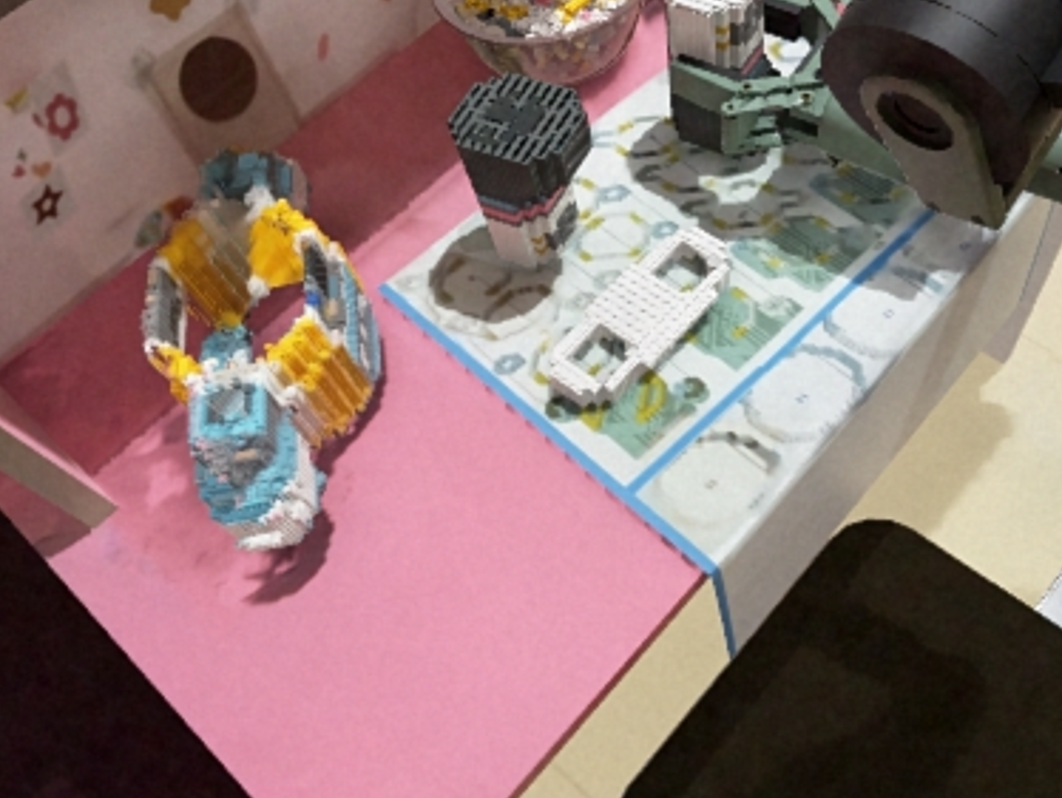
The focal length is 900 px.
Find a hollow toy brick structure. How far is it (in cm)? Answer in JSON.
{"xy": [716, 26], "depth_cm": 54.9}
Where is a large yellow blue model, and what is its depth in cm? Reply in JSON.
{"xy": [265, 481], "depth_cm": 48.3}
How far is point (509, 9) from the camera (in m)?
0.65
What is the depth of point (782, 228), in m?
0.60
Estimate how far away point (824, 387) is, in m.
0.54
